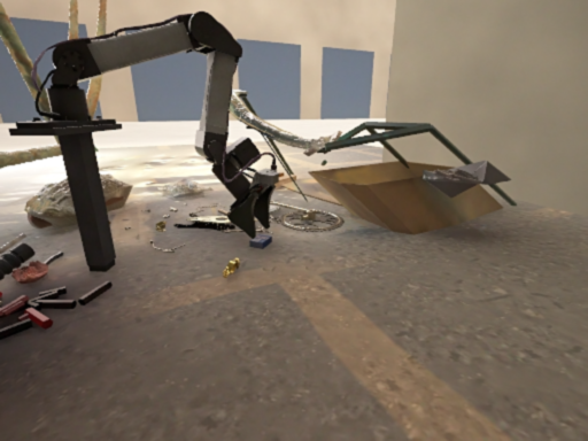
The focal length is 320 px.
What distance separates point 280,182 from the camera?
5.058 feet

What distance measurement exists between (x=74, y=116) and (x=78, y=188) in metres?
0.14

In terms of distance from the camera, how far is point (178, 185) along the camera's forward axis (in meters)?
1.42

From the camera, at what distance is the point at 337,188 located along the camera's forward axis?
0.95 m

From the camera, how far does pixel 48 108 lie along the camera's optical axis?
3.309 ft

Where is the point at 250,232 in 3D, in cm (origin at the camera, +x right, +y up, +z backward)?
(-11.0, -3.1, -82.7)

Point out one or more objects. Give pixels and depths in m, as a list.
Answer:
- open cardboard box (385,202): 0.889 m
- bicycle chainring (310,217): 1.062 m

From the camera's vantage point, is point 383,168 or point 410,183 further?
point 383,168

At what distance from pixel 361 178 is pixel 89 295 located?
2.846ft

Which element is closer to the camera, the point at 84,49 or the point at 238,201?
the point at 84,49

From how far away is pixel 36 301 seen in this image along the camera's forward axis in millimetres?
594

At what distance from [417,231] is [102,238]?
820 millimetres

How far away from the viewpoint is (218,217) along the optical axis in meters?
1.06

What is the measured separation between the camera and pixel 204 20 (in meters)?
0.69

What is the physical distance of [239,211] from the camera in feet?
2.62

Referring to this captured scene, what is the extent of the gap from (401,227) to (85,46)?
0.85 metres

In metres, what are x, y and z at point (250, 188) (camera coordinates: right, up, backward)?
(-0.106, 0.078, -0.798)

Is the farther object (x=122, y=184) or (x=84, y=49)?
(x=122, y=184)
